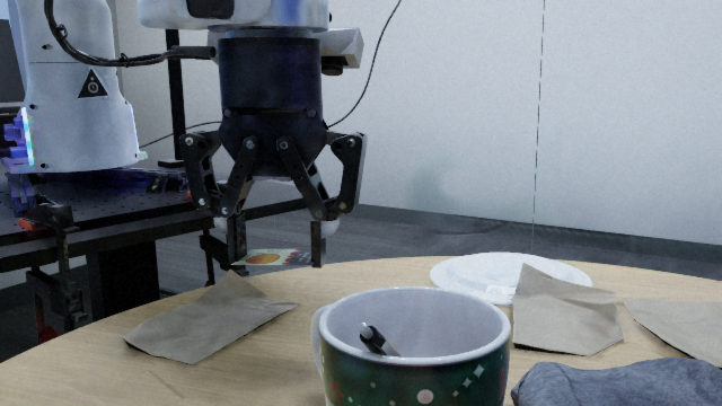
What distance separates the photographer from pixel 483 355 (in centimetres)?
33.4

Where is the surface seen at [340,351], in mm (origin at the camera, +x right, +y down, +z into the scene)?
(-12, 84, 343)

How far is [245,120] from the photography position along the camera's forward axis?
44.8 centimetres

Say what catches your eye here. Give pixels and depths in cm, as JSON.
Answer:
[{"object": "brown napkin", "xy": [246, 307], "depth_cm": 64.0}]

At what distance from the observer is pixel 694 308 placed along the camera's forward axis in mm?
618

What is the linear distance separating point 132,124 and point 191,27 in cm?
50.8

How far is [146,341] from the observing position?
1.824 ft

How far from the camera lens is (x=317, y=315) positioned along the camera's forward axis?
1.433ft

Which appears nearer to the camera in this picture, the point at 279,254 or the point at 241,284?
the point at 279,254

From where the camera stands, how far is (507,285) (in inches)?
26.04

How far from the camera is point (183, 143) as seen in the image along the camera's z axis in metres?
0.457

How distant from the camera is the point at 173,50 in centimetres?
46.4

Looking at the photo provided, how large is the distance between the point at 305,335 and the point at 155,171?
1.439 feet

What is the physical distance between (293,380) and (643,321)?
1.135 ft

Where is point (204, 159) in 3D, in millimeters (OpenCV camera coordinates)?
(-124, -34, 478)

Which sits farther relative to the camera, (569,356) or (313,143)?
(569,356)

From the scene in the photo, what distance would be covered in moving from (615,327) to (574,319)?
3.7 cm

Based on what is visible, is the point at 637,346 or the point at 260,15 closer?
the point at 260,15
